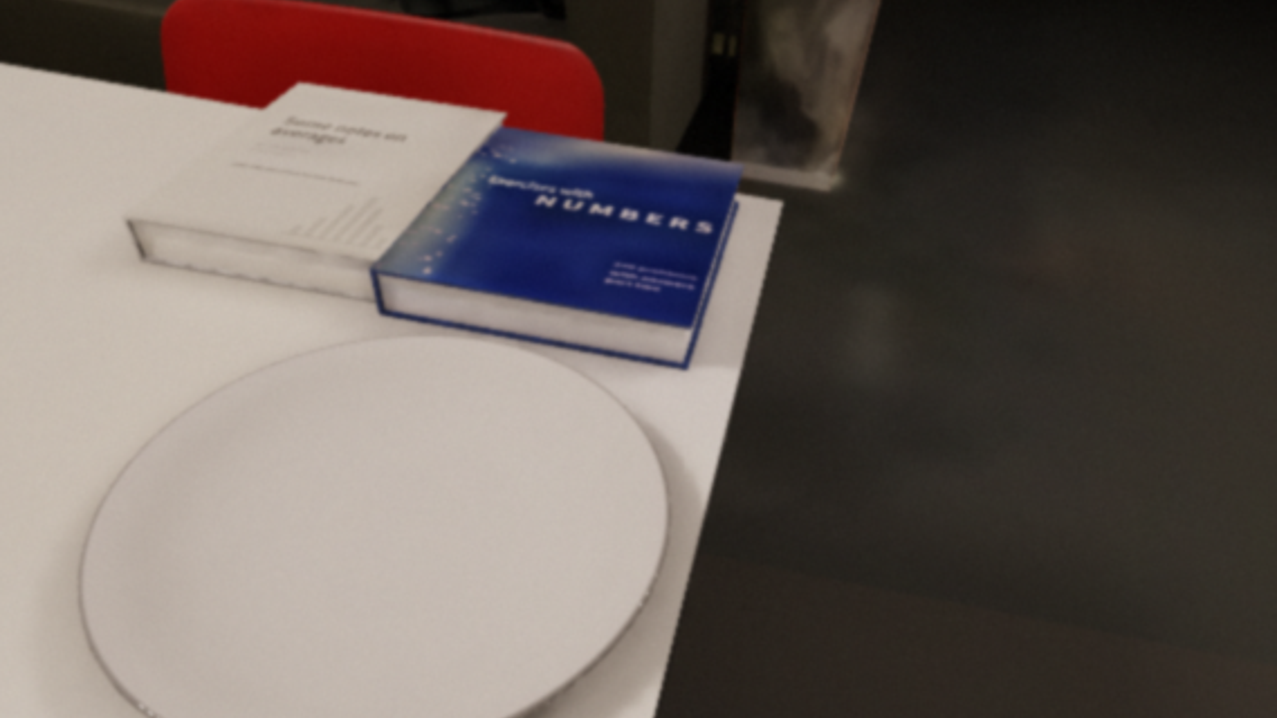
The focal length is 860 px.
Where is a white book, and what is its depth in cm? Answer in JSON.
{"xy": [288, 178], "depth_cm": 63.6}
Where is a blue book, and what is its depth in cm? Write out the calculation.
Location: (530, 252)
Endpoints: (419, 214), (720, 268)
Size in the image = √((720 - 419)² + (268 - 214)²) = 306 px
Actual size ≈ 21.9 cm
Distance from the camera = focal length × actual size / size in the image = 860 × 21.9 / 306 = 61.5 cm
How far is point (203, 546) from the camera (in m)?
0.43
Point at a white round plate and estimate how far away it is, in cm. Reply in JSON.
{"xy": [297, 571], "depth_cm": 43.2}
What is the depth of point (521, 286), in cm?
56.6
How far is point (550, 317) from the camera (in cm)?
57.1
